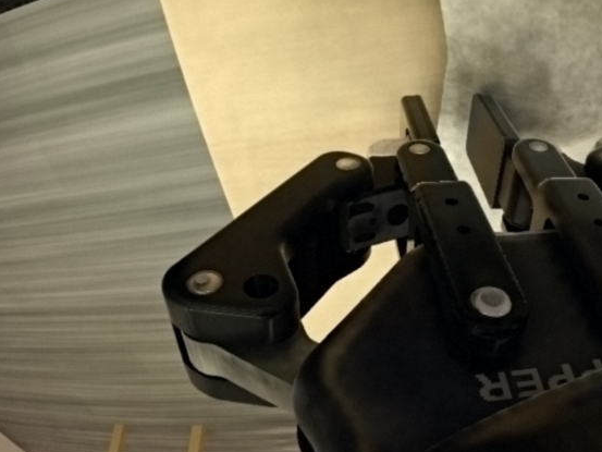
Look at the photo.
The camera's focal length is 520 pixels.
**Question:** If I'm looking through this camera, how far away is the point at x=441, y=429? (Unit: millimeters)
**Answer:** 63 mm, roughly.

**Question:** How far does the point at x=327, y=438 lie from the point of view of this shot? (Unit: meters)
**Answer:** That's 0.066 m.

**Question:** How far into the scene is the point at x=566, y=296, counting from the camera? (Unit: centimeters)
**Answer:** That's 8.0 cm.

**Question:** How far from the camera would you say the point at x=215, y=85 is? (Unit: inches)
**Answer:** Close to 7.3 in.

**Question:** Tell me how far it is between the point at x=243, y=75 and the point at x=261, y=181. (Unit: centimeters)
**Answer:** About 4.9 cm.

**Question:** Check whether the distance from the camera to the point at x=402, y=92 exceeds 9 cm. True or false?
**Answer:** True

